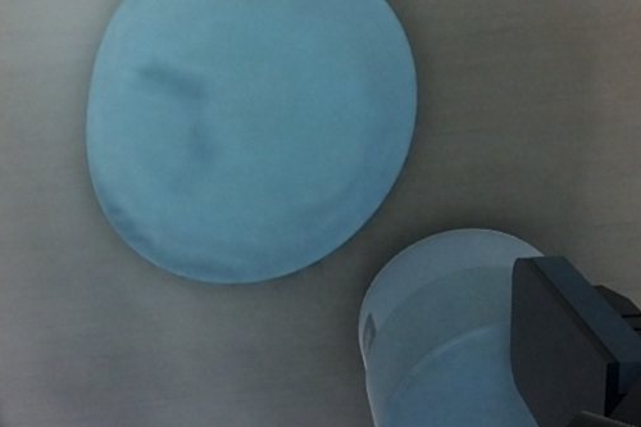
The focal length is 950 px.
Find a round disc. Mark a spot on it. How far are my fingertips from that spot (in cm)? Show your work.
Where the fingertips would meet: pixel (241, 311), depth ~ 15.5 cm
Round disc: pixel (290, 140), depth ~ 21.4 cm
Forward = object depth - fingertip depth = 21.4 - 15.5 = 5.9 cm
Right of the fingertips ~ 1.0 cm
Down from the fingertips ~ -2.7 cm
Straight-line distance = sqrt(forward**2 + right**2 + down**2) = sqrt(5.9**2 + 1.0**2 + (-2.7)**2) = 6.6 cm
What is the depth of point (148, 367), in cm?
23.8
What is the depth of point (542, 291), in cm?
13.4
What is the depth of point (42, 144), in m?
0.217
